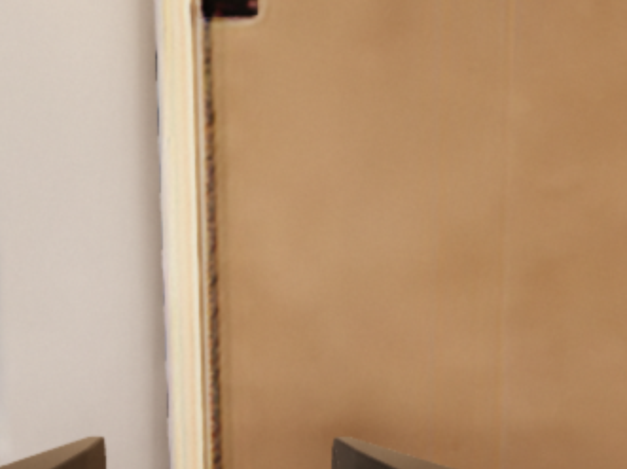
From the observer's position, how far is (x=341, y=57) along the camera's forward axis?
0.133 m

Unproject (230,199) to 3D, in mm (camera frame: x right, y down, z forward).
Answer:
(-16, -7, 135)

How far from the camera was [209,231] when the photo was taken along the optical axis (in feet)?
0.444

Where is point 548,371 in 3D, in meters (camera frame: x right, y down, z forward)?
(0.043, 0.026, 0.141)

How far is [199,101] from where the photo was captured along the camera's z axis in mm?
133

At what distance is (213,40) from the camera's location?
5.19 inches

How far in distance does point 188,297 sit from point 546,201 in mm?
67

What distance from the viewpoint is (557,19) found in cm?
13.5

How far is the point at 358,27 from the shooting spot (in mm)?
133

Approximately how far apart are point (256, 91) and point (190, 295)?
0.130 ft

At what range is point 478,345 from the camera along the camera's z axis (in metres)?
0.140

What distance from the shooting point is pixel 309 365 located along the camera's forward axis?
0.139 meters

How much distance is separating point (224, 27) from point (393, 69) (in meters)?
0.031

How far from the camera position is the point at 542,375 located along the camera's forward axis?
14.1cm

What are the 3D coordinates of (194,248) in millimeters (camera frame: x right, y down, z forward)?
(-22, 3, 127)

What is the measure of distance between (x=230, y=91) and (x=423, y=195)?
0.040 meters

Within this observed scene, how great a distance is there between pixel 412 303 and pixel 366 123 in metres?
0.034

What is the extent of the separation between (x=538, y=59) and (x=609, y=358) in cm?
5.6
